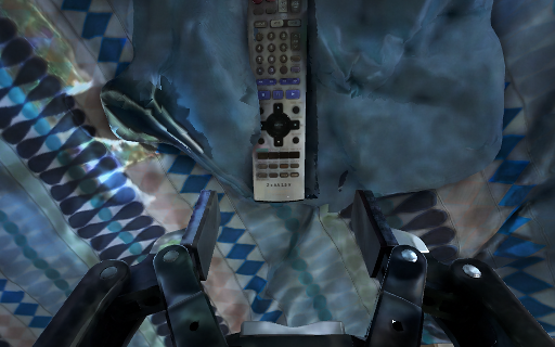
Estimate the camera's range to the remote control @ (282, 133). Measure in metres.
0.246 m
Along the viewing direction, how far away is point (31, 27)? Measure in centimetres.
25.0 cm
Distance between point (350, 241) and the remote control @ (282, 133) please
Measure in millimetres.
146 mm
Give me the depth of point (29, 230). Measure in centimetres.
32.2 cm
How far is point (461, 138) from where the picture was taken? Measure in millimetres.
226 mm
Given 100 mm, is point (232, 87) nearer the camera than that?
no
